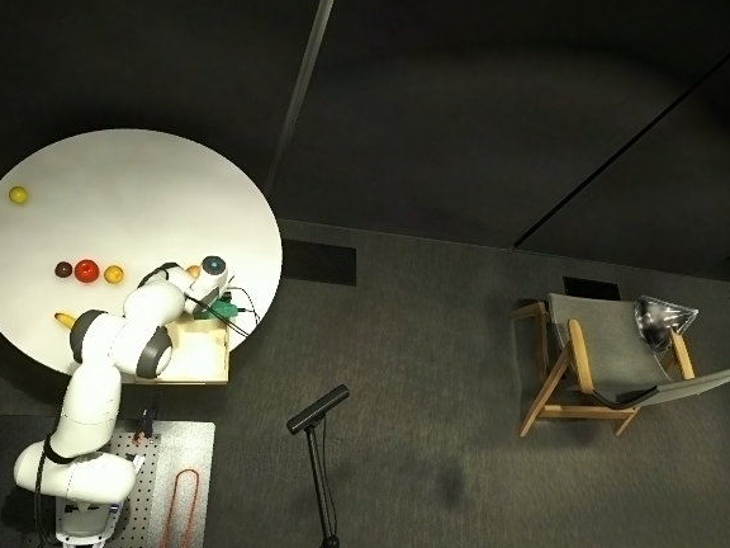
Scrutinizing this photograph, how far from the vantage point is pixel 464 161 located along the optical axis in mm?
2591

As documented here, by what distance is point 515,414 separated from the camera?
298.7 cm

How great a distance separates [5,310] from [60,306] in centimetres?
14.8

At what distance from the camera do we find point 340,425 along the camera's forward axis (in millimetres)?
2653

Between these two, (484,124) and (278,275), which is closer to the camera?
(278,275)

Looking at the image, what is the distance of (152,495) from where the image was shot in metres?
1.62

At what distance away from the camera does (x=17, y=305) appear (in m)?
1.74

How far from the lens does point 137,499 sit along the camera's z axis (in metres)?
1.61

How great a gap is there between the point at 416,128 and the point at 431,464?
163.7 centimetres

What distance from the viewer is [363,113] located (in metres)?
2.27

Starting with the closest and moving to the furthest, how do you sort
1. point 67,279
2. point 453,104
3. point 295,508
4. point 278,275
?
point 67,279
point 278,275
point 453,104
point 295,508

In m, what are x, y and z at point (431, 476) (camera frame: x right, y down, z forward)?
(0.333, 1.009, 2.691)

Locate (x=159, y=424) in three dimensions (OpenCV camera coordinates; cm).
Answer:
(-64.6, 47.2, 171.6)

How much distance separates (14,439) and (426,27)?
1.84m

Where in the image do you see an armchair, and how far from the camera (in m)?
(587, 339), 2.857 m

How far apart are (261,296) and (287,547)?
116.0 centimetres

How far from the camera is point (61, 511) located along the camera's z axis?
4.915 feet

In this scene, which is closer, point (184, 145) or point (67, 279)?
point (67, 279)
